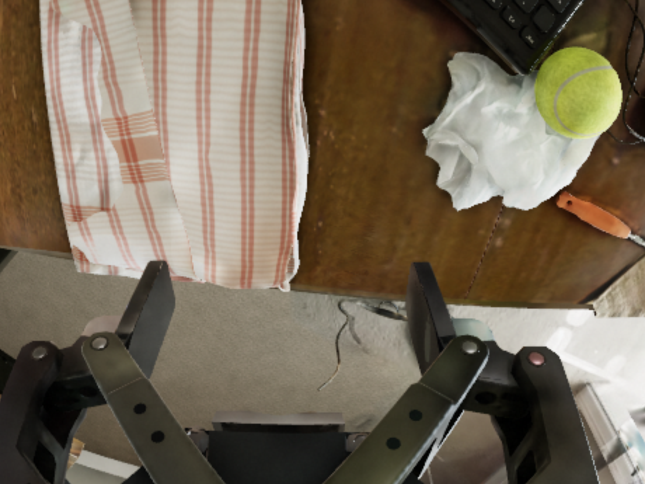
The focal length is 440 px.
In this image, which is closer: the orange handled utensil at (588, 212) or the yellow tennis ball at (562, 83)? The yellow tennis ball.
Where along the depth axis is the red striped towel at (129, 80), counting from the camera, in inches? 10.5 inches.
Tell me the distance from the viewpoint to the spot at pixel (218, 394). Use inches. 65.8 inches.
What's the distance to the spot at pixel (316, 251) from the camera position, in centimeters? 36.1 centimeters.
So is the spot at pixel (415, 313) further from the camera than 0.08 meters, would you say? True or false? True.
